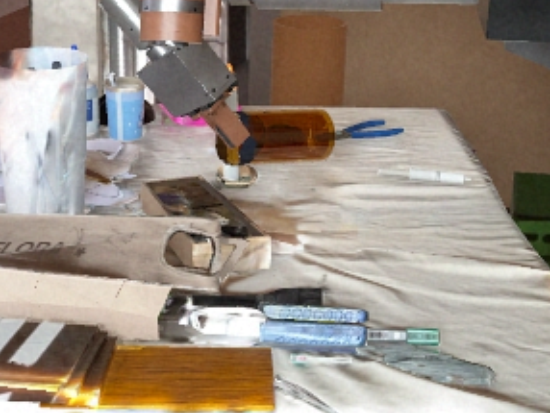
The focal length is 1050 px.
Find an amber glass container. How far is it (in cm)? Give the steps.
Pixel: (289, 133)
Endpoints: (273, 109), (276, 162)
Size in pixels = sqrt((276 - 273)^2 + (162 - 109)^2) = 53 px
Actual size ≈ 7.3 cm
Distance = focal length * actual size / size in pixels = 1050 * 7.3 / 53 = 144.6 cm
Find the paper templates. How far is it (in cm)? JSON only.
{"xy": [122, 168], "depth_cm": 153.5}
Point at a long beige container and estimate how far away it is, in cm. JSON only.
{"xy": [114, 252], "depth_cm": 112.9}
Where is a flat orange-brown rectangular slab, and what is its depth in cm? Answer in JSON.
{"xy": [162, 369], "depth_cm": 103.1}
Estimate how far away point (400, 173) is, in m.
1.553
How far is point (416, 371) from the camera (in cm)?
102.2
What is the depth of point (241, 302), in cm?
115.9
